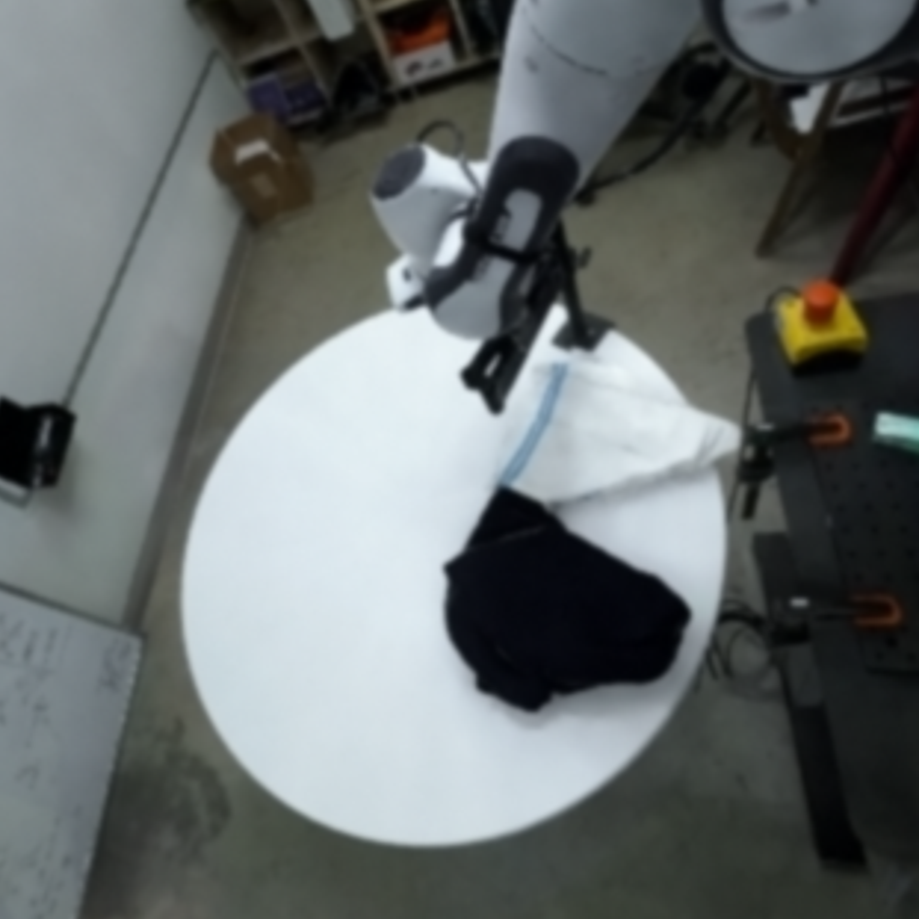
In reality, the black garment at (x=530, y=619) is 28.3 centimeters wide.
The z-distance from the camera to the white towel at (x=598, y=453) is 97.9 centimeters.
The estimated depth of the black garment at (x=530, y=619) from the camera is 83.0 centimeters.
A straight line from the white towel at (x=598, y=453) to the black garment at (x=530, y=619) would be 27.7 centimeters long.
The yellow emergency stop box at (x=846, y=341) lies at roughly 76.9 centimeters from the camera.
